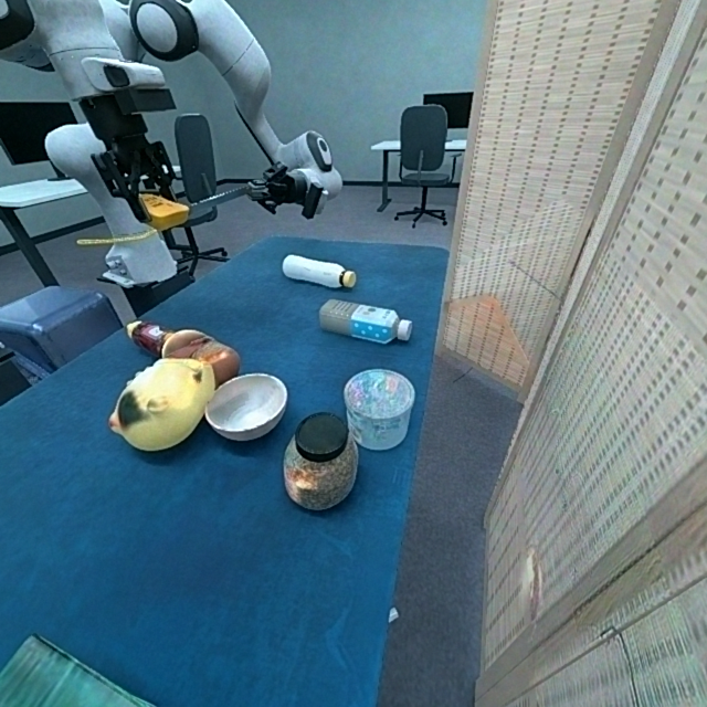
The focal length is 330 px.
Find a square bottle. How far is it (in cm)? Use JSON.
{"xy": [382, 322], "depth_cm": 65.8}
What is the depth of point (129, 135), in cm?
48.9
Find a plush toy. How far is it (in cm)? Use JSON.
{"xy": [176, 409], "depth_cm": 42.8}
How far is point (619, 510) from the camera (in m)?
0.35
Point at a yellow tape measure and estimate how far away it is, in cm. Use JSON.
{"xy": [160, 208], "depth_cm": 56.0}
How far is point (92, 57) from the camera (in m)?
0.43
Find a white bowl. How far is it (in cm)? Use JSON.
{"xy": [250, 413], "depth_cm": 53.6}
